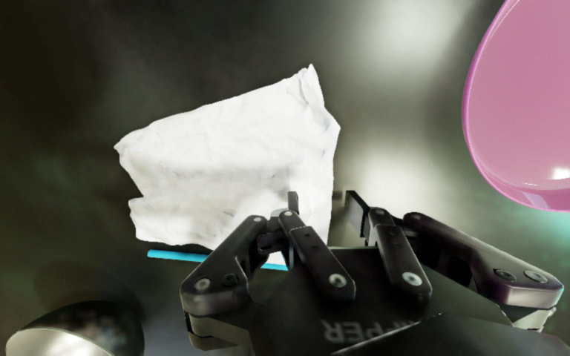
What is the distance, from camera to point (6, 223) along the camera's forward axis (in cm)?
21.6

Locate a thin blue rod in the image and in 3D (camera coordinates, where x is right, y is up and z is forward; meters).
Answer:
(158, 254), at (-0.132, -0.080, 0.207)

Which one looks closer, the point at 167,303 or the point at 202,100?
the point at 202,100

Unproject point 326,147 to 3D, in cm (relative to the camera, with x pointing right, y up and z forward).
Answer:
(3.4, 2.5, 16.2)

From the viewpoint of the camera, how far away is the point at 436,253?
0.111 meters

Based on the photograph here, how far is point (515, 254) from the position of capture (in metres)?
0.188

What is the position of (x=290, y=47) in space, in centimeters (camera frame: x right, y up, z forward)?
(0.4, 9.6, 14.5)

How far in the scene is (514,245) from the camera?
0.186 metres

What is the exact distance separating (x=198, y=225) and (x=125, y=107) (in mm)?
121

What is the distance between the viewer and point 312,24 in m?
0.140

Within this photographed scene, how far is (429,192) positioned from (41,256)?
1.371ft

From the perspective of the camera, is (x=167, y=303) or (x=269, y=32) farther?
(x=167, y=303)

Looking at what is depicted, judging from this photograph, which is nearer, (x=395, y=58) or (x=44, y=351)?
(x=395, y=58)

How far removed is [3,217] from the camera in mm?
213

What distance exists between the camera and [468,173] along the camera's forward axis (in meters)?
0.167

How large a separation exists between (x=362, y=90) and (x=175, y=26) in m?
0.146

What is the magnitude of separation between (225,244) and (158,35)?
0.532 ft

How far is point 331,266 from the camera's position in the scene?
73 mm
